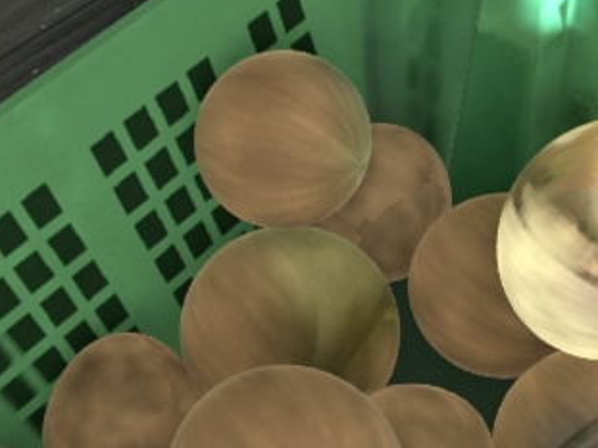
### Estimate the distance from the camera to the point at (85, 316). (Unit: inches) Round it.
21

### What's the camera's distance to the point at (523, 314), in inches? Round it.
16

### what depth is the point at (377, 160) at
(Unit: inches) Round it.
21

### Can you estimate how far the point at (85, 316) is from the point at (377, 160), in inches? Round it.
8

